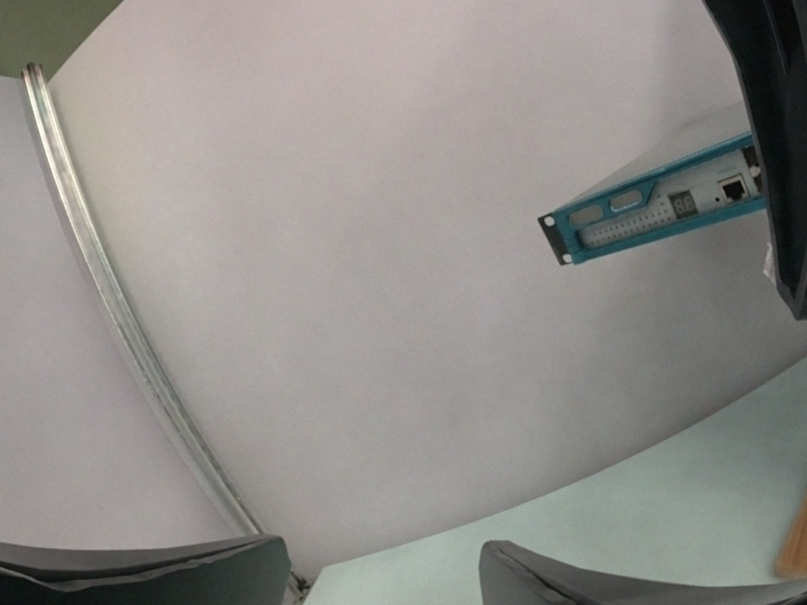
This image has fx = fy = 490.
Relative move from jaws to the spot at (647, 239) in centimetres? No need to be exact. right by 15 centimetres / up by 1 centimetre / forward by 22 centimetres
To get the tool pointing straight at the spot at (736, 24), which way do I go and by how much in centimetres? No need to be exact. right by 6 centimetres / up by 10 centimetres
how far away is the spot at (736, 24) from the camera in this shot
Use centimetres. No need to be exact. 6 centimetres
